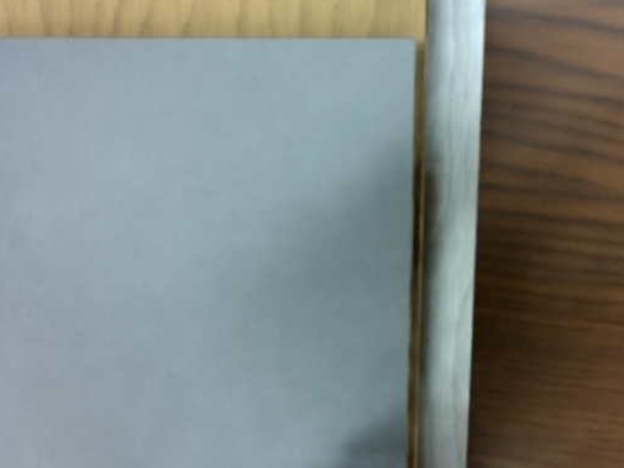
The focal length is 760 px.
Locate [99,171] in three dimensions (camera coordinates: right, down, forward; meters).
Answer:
(-0.030, -0.009, 0.110)

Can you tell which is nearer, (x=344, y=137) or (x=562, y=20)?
(x=344, y=137)

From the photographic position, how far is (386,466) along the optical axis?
11.0 centimetres

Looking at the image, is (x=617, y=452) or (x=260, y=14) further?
(x=617, y=452)

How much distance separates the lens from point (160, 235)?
110 millimetres

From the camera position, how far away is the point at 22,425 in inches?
4.73

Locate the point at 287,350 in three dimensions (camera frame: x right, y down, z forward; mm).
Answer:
(-4, 17, 110)

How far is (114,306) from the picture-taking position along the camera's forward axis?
114mm

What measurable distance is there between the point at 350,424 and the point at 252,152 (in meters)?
0.041

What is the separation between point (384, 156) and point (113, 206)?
3.9 cm

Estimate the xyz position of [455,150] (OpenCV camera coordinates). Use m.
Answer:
(0.021, -0.012, 0.112)

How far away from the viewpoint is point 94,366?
0.380 feet

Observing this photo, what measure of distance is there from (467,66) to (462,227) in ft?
0.077

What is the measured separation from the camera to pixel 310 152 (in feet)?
0.341

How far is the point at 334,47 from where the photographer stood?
10.1 cm

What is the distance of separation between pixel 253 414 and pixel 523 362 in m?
0.146

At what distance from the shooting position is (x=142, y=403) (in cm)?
11.5

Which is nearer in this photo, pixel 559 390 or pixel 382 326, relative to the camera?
pixel 382 326

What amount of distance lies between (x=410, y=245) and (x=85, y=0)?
0.057m

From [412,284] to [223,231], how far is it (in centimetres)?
2.8

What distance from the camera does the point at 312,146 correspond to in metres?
0.104
